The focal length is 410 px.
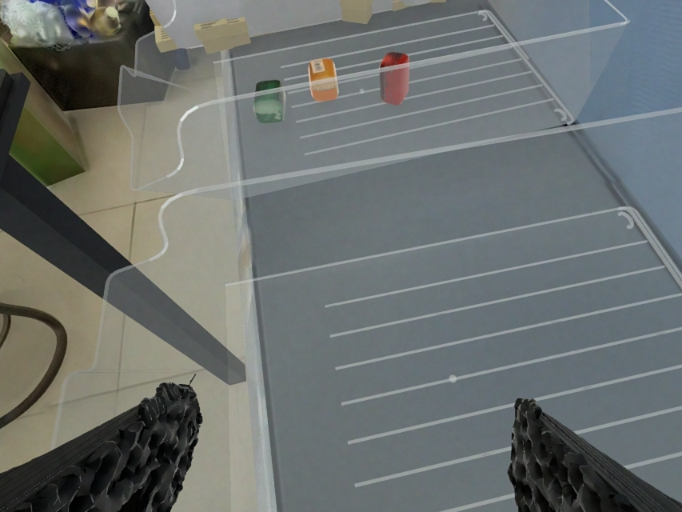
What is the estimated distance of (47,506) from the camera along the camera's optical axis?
56mm

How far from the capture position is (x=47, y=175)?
142.4 centimetres

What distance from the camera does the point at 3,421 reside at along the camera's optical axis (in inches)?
39.98

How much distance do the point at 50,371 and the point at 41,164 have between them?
709 mm

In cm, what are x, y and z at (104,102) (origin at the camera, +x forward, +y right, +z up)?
(162.0, -89.5, 58.5)

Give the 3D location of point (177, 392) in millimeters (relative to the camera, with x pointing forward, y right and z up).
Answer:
(90, -35, -29)

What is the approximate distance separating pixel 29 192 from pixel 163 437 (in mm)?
462

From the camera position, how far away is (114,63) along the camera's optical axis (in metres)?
1.489

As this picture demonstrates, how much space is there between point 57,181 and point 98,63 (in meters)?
0.436

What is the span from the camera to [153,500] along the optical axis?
8.5 centimetres

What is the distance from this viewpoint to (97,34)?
4.636 ft

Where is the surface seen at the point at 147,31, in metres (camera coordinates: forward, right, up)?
(1.535, -0.697, 0.818)

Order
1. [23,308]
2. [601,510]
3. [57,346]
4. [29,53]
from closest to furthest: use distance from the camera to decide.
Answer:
[601,510] < [23,308] < [57,346] < [29,53]

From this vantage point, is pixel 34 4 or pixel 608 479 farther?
pixel 34 4

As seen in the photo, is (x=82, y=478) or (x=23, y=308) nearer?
(x=82, y=478)

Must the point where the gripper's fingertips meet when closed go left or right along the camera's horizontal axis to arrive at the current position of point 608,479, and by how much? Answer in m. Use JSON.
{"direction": "right", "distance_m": 0.038}

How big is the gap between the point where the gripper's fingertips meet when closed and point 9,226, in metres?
0.493

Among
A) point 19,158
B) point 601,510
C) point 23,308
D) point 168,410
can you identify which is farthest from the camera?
point 19,158

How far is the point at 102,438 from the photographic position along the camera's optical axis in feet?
0.232

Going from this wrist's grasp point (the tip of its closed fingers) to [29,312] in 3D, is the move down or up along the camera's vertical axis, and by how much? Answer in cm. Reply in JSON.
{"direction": "down", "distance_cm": 9.3}

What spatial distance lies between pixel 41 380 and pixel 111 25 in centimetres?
108.5

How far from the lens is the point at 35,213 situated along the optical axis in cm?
43.9

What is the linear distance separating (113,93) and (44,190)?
1.355 metres

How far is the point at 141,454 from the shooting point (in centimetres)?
7.6

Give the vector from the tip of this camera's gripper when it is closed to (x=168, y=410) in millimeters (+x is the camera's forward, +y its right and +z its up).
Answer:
(-12, -38, 6)

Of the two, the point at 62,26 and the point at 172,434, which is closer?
the point at 172,434

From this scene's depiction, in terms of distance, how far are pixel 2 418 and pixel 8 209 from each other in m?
0.867
